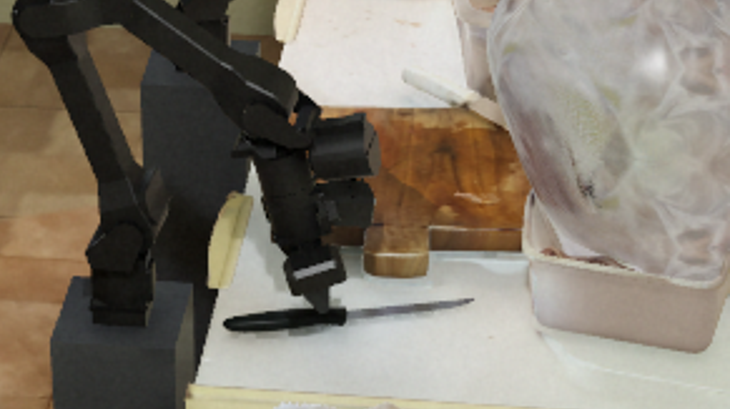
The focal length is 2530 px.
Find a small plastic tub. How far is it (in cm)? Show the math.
Pixel: (570, 292)
Opposite edges: (524, 255), (721, 313)
Apparent span = sqrt((721 - 524)**2 + (313 - 255)**2) = 205 px
Actual span ~ 21.8 cm
Depth = focal length * actual span / apparent span = 2530 * 21.8 / 205 = 269.0 cm
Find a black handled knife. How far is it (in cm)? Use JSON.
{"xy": [272, 324], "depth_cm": 277.9}
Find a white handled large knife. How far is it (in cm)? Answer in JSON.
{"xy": [452, 99], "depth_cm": 314.1}
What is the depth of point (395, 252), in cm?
285.4
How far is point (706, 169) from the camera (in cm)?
264.1
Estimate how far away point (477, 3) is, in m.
3.437
